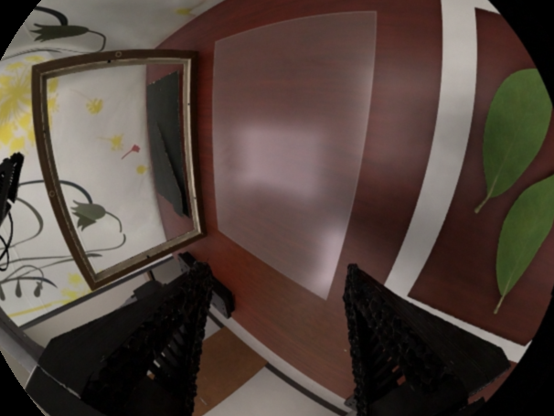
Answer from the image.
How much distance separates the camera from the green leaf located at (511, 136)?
~7.3 centimetres.
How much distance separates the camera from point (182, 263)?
~49.0 centimetres.
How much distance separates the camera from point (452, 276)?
~12.9 centimetres.
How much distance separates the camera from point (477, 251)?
~11.0 centimetres.
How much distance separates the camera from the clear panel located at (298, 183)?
~20.5 centimetres.
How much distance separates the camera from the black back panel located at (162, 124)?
~38.8 centimetres.
